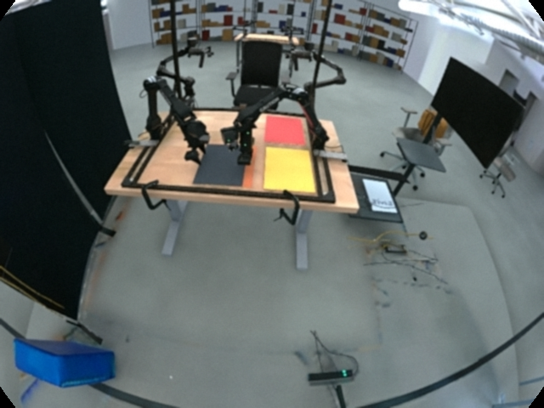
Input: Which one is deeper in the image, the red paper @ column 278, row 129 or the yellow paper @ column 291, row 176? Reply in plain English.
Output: The red paper is farther.
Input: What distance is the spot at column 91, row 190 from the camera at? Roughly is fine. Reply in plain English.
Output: Roughly 1.4 m.
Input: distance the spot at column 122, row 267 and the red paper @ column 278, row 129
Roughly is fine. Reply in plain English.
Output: I'd say 1.5 m.
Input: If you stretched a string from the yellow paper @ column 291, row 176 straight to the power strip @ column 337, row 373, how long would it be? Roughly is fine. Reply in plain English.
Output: Close to 1.2 m.
